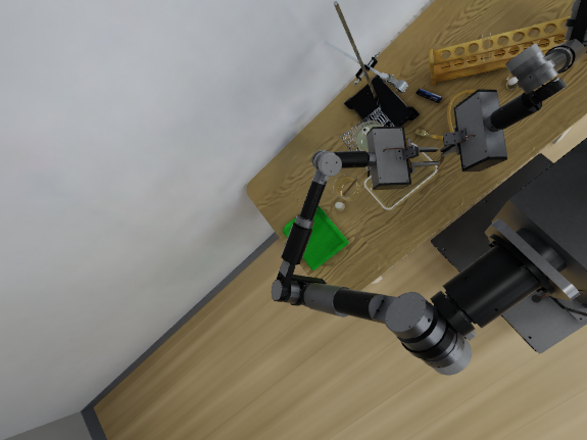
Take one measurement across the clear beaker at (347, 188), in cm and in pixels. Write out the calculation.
True size ~ 9.9 cm
Edges: (336, 178), (357, 198)
Apparent size = sqrt((357 - 336)**2 + (198 - 178)**2) = 29 px
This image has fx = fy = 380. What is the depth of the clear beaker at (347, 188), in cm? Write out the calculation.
Depth = focal length * true size / apparent size = 380 * 9.9 / 29 = 129.7 cm
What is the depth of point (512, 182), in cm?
145.4
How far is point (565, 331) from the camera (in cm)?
133.5
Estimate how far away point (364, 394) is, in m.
1.956
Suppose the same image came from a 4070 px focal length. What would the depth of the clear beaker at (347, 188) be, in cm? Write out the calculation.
Depth = focal length * true size / apparent size = 4070 * 9.9 / 29 = 1389.4 cm
